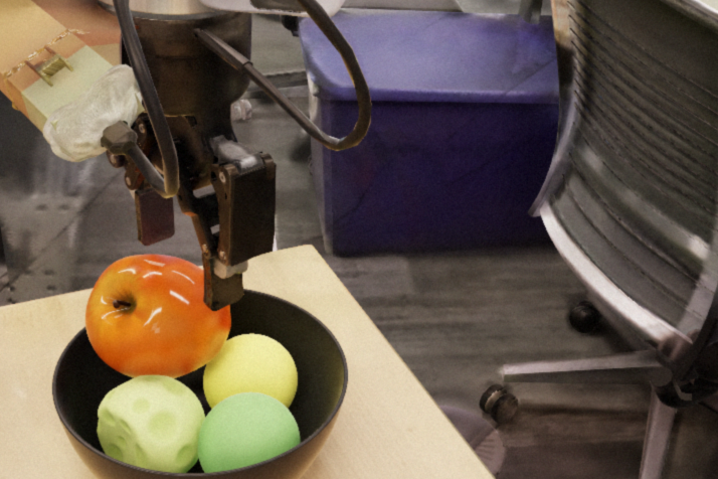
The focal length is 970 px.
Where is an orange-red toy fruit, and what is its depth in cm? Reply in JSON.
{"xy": [148, 295], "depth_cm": 55.9}
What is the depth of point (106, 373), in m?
0.616
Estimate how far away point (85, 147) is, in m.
0.394
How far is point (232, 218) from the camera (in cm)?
48.2
